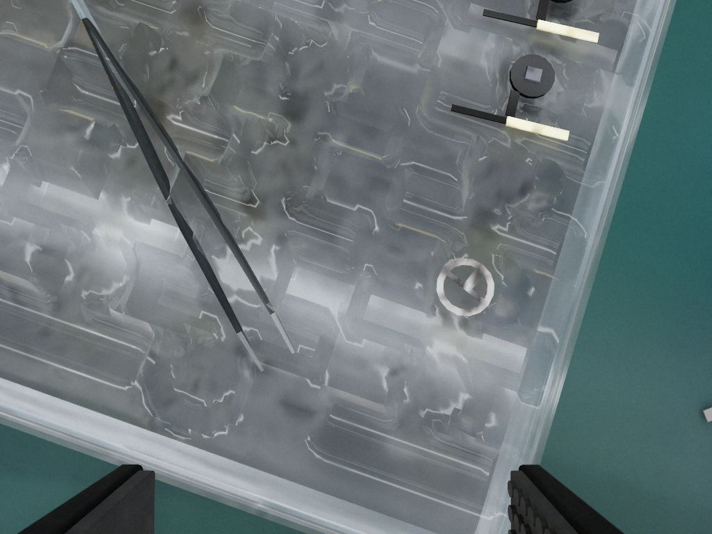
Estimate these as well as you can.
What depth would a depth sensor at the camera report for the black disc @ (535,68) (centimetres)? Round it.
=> Depth: 16 cm.
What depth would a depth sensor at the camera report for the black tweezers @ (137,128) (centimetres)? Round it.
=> Depth: 15 cm.
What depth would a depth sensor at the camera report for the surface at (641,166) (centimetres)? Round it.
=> Depth: 16 cm.
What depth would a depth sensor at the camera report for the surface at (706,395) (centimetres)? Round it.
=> Depth: 16 cm.
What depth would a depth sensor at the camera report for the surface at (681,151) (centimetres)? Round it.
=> Depth: 16 cm.
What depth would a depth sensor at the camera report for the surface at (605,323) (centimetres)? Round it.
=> Depth: 16 cm.
